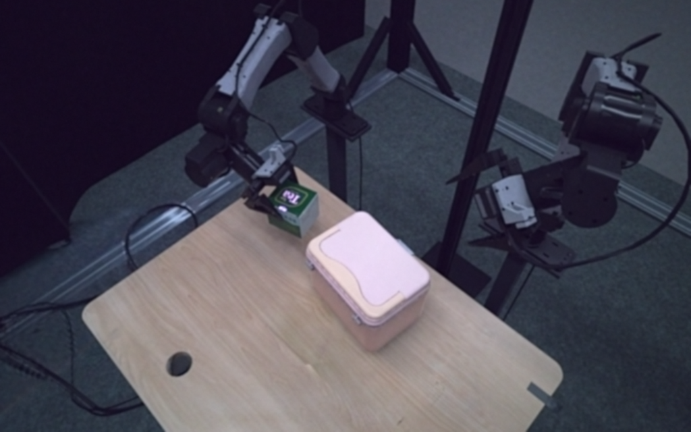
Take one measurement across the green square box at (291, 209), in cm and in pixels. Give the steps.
Physical size ~ 10.4 cm
Endpoints: (282, 230), (302, 186)
Apparent size = sqrt((302 - 282)**2 + (230 - 186)**2) = 48 px
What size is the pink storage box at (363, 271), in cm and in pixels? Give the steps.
Physical size ~ 24.7 cm
Endpoints: (328, 229), (408, 325)
Apparent size = sqrt((408 - 328)**2 + (325 - 229)**2) = 125 px
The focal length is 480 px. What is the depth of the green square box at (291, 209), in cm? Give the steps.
Distance from the camera = focal length * physical size / apparent size = 480 * 10.4 / 48 = 104.0 cm
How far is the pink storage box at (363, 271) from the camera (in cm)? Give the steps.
Distance from the camera = focal length * physical size / apparent size = 480 * 24.7 / 125 = 94.8 cm
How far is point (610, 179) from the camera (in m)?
0.52
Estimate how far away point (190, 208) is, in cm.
193.0
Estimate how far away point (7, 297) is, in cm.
171.7
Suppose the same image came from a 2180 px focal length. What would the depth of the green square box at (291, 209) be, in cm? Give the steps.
Distance from the camera = focal length * physical size / apparent size = 2180 * 10.4 / 48 = 472.3 cm
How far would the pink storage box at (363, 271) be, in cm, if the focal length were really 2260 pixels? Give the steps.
Distance from the camera = focal length * physical size / apparent size = 2260 * 24.7 / 125 = 446.6 cm
